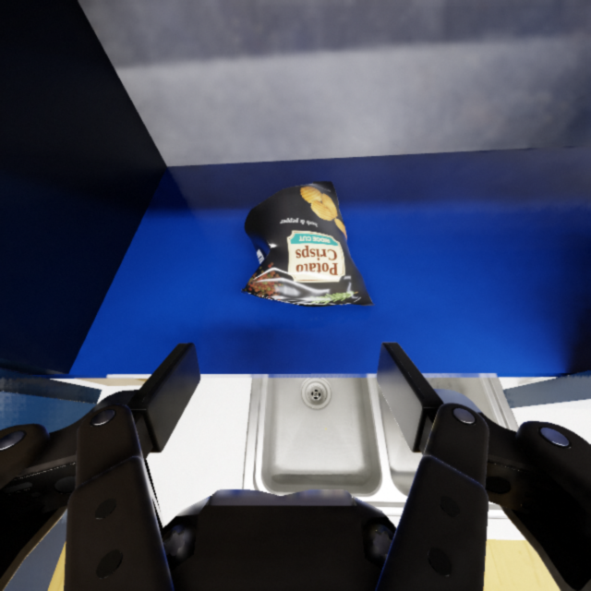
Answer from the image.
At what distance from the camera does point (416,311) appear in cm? ~23.2 cm
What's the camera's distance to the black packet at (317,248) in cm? ~21.7 cm
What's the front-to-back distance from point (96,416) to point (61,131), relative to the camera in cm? ~15.4 cm
